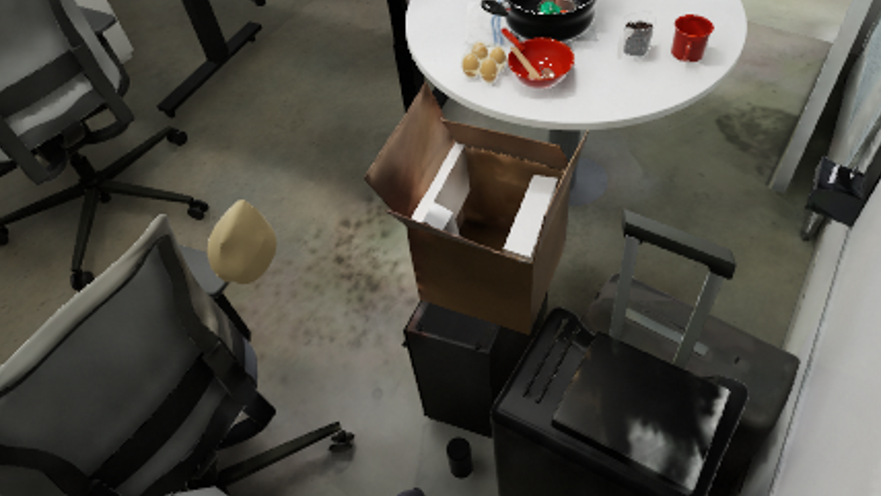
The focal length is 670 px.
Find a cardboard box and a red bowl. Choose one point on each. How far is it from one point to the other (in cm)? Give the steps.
Cardboard box: at (509, 208), depth ≈ 154.8 cm
Red bowl: at (560, 60), depth ≈ 164.5 cm
Difference across the image ≈ 38.8 cm
Depth difference = 164.5 − 154.8 = 9.7 cm
Distance = √(difference across the image² + depth difference²) = √(38.8² + 9.7²) = 40.0 cm
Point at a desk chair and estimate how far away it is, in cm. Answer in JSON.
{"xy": [95, 408], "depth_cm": 110.2}
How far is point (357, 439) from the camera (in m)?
1.80
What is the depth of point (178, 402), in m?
1.24
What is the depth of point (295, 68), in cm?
284.1
